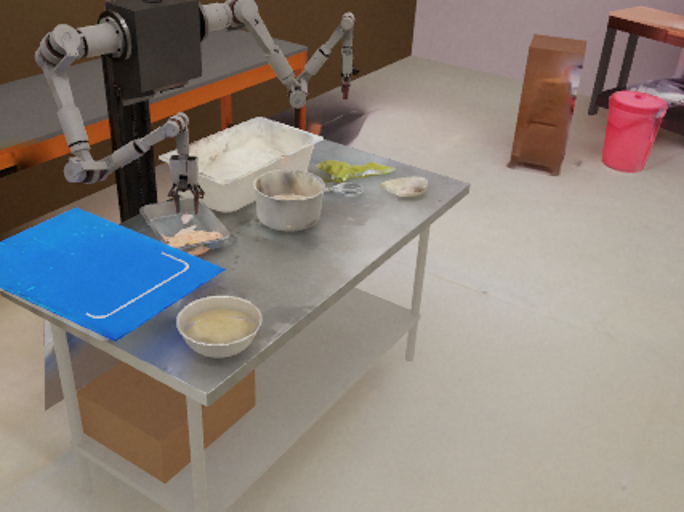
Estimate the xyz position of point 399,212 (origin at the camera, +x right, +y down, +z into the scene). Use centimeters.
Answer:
(20.4, -15.6, 266.2)

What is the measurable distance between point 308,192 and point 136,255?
0.711 metres

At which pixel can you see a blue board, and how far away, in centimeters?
(82, 263), 208.8 centimeters

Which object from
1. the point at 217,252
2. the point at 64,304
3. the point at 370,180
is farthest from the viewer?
the point at 370,180

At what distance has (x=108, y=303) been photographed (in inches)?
76.19

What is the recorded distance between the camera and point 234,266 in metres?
2.302

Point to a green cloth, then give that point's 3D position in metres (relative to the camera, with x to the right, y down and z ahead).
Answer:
[348,172], at (0.024, -0.320, 2.861)

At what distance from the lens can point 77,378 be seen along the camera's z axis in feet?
8.009

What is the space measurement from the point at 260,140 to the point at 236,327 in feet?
3.878

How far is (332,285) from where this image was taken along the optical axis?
223.6 centimetres

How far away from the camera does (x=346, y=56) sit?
3000 mm

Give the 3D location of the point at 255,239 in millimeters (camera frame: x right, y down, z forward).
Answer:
(-281, -55, 2449)

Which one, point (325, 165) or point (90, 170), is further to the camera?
point (325, 165)

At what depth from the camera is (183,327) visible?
1.954m

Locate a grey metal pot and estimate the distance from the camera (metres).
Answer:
[298, 215], 2.462 metres

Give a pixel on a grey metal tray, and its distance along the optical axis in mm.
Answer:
(154, 213), 2518 mm

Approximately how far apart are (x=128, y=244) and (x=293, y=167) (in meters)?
0.779

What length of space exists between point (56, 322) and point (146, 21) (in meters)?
1.056

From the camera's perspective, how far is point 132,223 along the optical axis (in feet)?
8.203

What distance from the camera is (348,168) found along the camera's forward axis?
9.485 ft

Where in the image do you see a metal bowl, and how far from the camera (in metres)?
(233, 324), 1.983 metres

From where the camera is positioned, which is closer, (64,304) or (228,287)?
(64,304)
